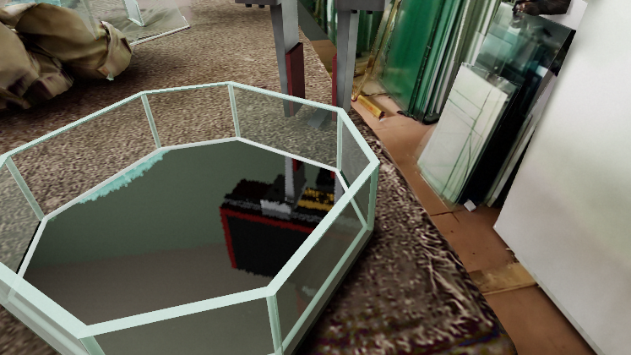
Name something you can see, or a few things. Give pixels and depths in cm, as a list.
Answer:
- beige cloth rag (51, 43): 29.2 cm

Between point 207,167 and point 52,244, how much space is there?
0.078 metres

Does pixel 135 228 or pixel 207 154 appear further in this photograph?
pixel 207 154

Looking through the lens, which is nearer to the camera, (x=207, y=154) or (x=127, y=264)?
(x=127, y=264)

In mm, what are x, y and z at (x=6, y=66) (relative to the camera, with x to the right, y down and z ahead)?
(-203, -73, 255)

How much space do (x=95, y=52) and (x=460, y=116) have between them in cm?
122.1

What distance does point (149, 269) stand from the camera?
6.16 inches

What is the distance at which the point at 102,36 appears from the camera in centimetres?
30.6

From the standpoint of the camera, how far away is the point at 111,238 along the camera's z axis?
17.1cm

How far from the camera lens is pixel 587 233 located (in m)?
0.914

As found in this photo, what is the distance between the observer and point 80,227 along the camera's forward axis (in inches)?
6.95

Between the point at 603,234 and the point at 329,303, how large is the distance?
97.9cm

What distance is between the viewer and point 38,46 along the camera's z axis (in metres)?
0.293

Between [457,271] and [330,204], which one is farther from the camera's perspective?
[330,204]

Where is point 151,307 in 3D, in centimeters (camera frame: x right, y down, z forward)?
(-6.0, 4.8, 14.2)

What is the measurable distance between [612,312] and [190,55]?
3.321 feet

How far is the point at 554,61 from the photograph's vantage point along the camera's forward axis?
106.9cm

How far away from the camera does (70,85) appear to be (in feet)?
1.024
